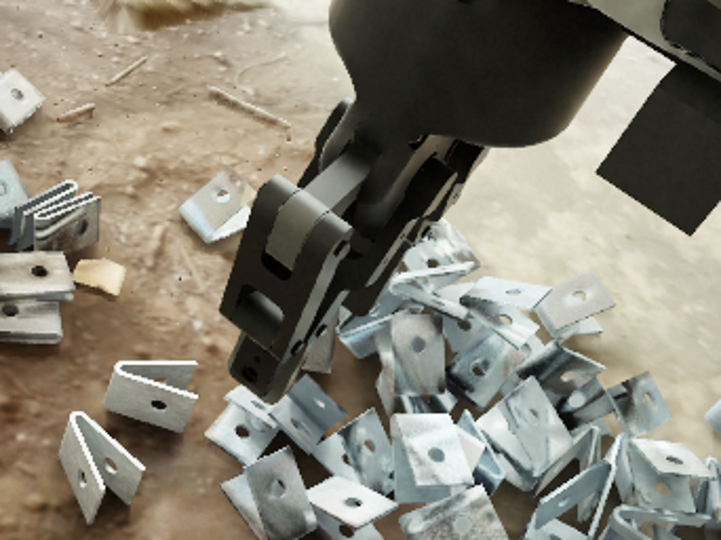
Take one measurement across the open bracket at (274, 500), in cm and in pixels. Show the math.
Actual span ≈ 3.3 cm
Edge pixels: (240, 518), (303, 486)
Apparent span = √((303 − 240)² + (518 − 486)²) = 71 px
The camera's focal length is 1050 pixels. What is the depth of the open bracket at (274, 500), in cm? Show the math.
Depth = focal length × actual span / apparent span = 1050 × 3.3 / 71 = 48.8 cm
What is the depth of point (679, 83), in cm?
22.6
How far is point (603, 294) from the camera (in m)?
0.632
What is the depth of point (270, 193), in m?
0.268
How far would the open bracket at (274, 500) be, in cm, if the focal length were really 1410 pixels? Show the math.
Depth = focal length × actual span / apparent span = 1410 × 3.3 / 71 = 65.5 cm
